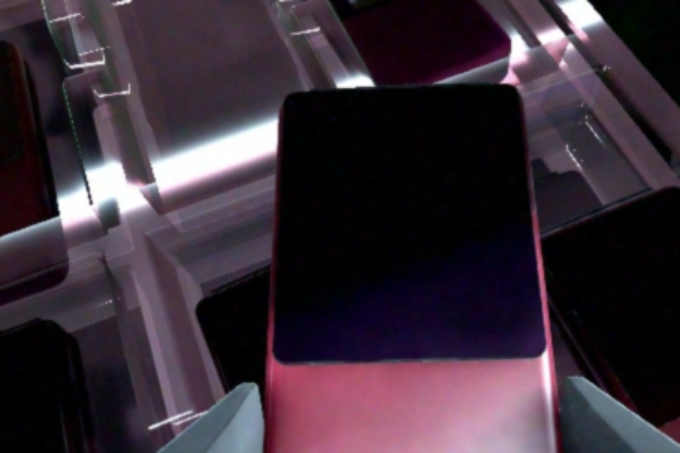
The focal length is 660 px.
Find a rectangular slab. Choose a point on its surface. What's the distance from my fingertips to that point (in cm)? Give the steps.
Where the fingertips would meet: at (410, 407), depth: about 11.6 cm
Rectangular slab: at (389, 183), depth: about 13.2 cm
Forward = object depth - fingertip depth = 13.2 - 11.6 = 1.6 cm
Right of the fingertips: about -0.4 cm
Down from the fingertips: about -4.1 cm
Straight-line distance = sqrt(forward^2 + right^2 + down^2) = sqrt(1.6^2 + (-0.4)^2 + (-4.1)^2) = 4.4 cm
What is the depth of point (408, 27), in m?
0.236
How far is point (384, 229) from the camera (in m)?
0.128
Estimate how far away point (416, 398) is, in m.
0.117
